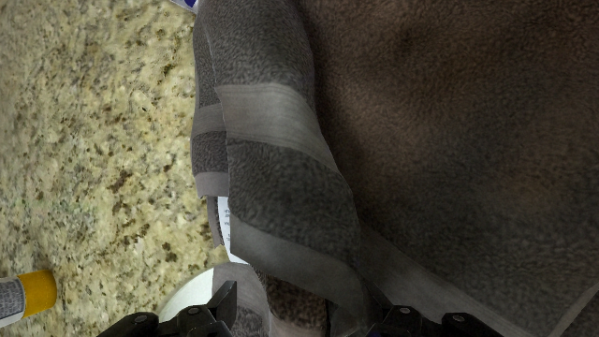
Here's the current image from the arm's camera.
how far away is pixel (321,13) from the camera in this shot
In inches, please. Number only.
7.2

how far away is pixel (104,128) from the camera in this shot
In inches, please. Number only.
10.8

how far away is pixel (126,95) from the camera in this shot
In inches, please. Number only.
10.5

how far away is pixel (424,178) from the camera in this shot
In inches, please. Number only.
6.1

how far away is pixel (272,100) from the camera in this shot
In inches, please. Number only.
4.9

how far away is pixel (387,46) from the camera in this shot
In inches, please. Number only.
6.7

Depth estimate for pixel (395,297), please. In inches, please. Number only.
6.2

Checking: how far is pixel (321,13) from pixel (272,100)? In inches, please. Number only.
4.1

